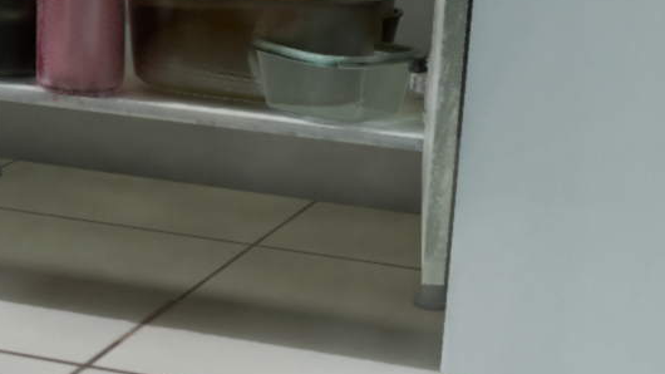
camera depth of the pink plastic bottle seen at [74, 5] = 1.52 m
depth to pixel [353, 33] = 1.53 m
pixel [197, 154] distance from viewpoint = 2.17 m
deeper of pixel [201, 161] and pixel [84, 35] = pixel [201, 161]
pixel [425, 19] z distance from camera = 1.97 m
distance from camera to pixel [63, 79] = 1.54 m
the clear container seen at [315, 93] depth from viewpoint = 1.50 m
